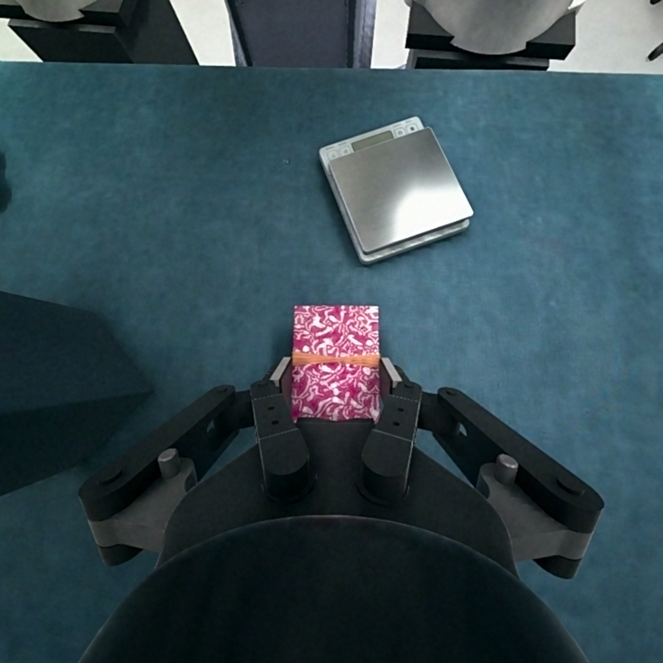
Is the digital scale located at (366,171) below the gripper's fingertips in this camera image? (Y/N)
N.
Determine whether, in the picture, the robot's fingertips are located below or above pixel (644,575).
Above.
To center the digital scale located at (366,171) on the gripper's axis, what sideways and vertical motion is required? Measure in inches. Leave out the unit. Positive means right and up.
(1.1, 6.2)
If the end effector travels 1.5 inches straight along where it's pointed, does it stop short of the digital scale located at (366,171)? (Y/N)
Y.
